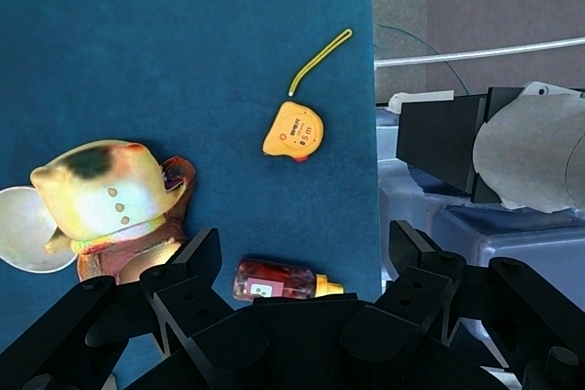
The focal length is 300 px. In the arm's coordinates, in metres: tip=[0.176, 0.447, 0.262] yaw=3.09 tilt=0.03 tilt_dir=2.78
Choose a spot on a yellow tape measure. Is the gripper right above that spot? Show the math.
Yellow tape measure: at (286, 131)
Going straight down, the gripper lands at: (298, 157)
Offset right in the picture: about -0.015 m
Offset up in the picture: about 0.035 m
Picture right, in the arm's axes = (cos(yaw), sin(yaw)) = (cos(3.09), sin(3.09)) = (-0.999, 0.052)
Picture up, in the arm's axes = (-sin(yaw), cos(yaw)) = (-0.052, -0.999)
Move = offset right * picture right + offset up * picture up = -0.015 * (-0.999, 0.052) + 0.035 * (-0.052, -0.999) = (0.013, -0.036) m
Goal = tip + move = (0.176, 0.447) + (0.013, -0.036) = (0.189, 0.411) m
Distance to move = sqrt(0.013^2 + (-0.036)^2) = 0.038 m
Lined up (within 0.02 m)? 0.038 >= 0.02, so no
